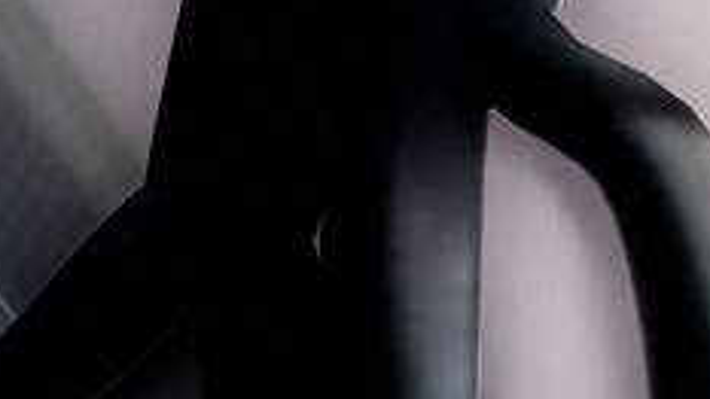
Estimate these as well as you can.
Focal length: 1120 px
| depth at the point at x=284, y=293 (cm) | 9.9 |
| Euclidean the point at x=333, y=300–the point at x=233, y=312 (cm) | 0.9 |
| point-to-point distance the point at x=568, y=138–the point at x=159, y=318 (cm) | 3.9 |
